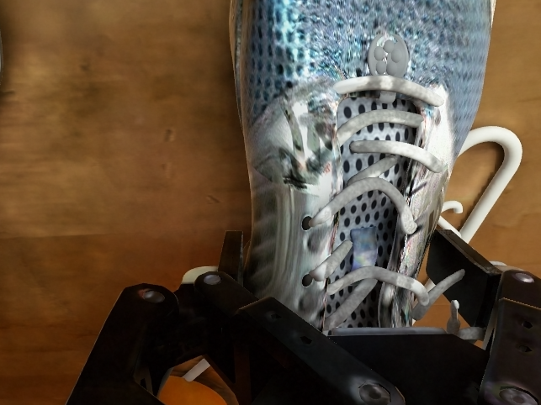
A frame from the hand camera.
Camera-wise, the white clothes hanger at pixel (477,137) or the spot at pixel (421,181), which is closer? spot at pixel (421,181)
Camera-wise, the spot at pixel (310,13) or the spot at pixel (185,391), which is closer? spot at pixel (310,13)
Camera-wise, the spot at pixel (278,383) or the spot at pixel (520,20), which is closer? spot at pixel (278,383)
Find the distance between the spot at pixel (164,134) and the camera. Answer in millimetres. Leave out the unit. 195
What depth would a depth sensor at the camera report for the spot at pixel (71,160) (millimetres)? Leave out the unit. 200
